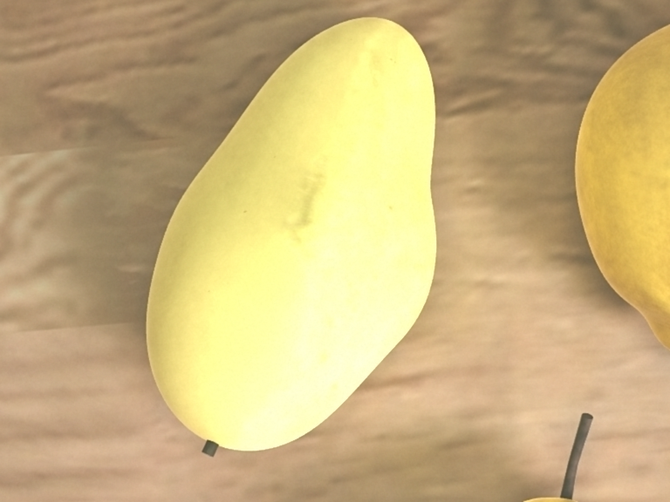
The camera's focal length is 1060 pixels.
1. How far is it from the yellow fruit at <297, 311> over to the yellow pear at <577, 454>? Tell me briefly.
Roughly 3.0 inches.
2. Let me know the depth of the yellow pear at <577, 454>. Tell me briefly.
9.6 inches from the camera.
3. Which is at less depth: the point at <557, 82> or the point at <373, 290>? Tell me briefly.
The point at <373, 290>, by the look of it.
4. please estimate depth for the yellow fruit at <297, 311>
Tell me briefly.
8.8 inches or so.
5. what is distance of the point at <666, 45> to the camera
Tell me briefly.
9.0 inches from the camera.
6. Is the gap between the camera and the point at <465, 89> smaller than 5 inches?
nope
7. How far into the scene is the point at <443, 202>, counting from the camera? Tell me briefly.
It's roughly 11.1 inches from the lens.
